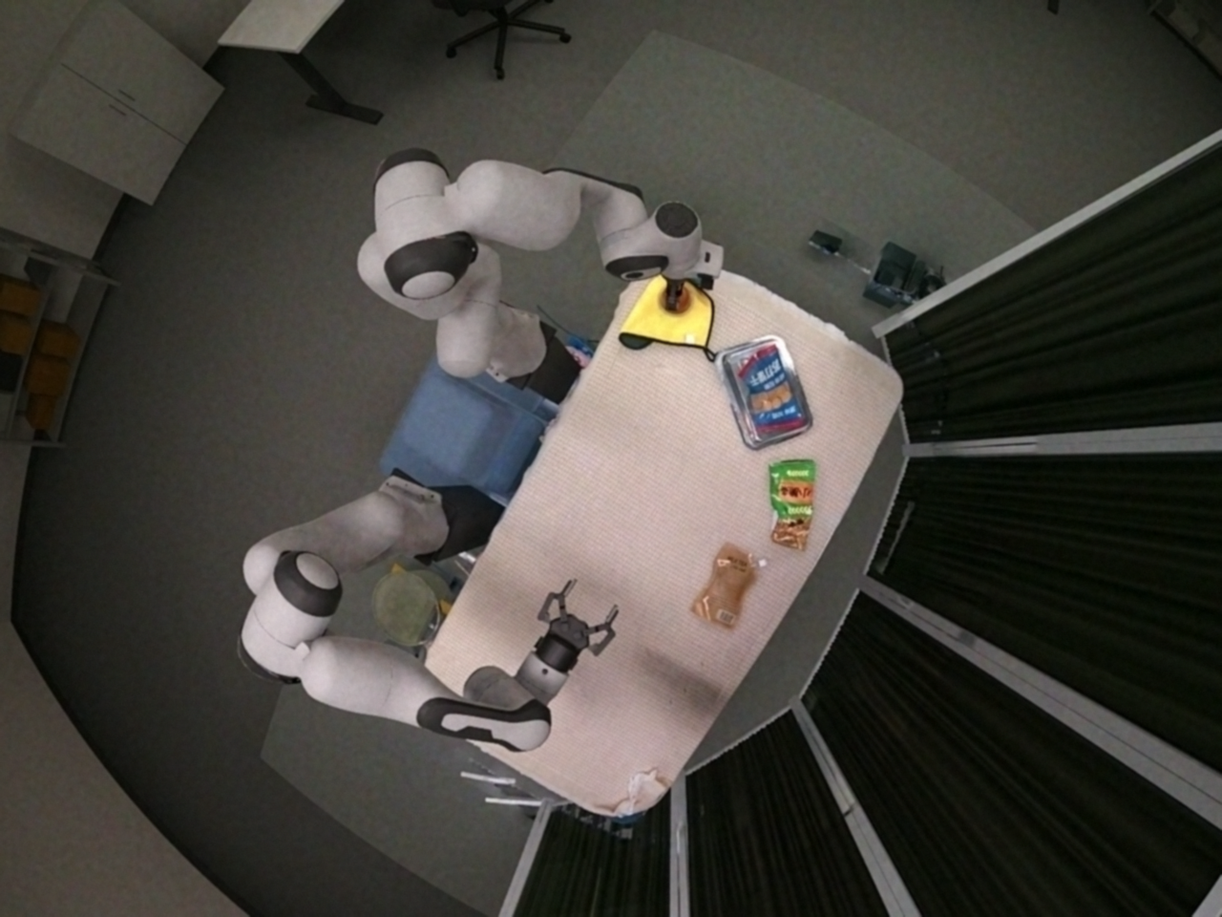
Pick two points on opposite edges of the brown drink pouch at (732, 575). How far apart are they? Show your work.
Physical span ≈ 18.8 cm
Edge pixels: (710, 622), (745, 550)
Apparent span = √((745 − 710)² + (622 − 550)²) = 80 px
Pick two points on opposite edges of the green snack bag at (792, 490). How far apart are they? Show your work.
Physical span ≈ 20.6 cm
Edge pixels: (792, 459), (792, 548)
Apparent span = 548 − 459 = 89 px
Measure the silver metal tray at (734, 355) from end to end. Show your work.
Physical span ≈ 24.6 cm
Edge pixels: (745, 343), (783, 442)
Apparent span = √((783 − 745)² + (442 − 343)²) = 106 px
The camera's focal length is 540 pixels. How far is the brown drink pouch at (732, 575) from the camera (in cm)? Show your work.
Depth = focal length × physical span ÷ apparent span = 540 × 18.8 ÷ 80 = 126.9 cm
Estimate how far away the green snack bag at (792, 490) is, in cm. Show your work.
Depth = focal length × physical span ÷ apparent span = 540 × 20.6 ÷ 89 = 125.0 cm
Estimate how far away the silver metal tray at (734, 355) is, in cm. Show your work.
Depth = focal length × physical span ÷ apparent span = 540 × 24.6 ÷ 106 = 125.3 cm
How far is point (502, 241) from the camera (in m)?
0.68
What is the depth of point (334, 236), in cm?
218.7
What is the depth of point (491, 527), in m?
1.66
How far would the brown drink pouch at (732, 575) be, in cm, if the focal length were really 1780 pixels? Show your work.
Depth = focal length × physical span ÷ apparent span = 1780 × 18.8 ÷ 80 = 418.3 cm
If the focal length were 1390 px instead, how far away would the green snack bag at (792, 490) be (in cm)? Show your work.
Depth = focal length × physical span ÷ apparent span = 1390 × 20.6 ÷ 89 = 321.7 cm
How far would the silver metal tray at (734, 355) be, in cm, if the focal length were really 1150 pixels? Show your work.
Depth = focal length × physical span ÷ apparent span = 1150 × 24.6 ÷ 106 = 266.9 cm
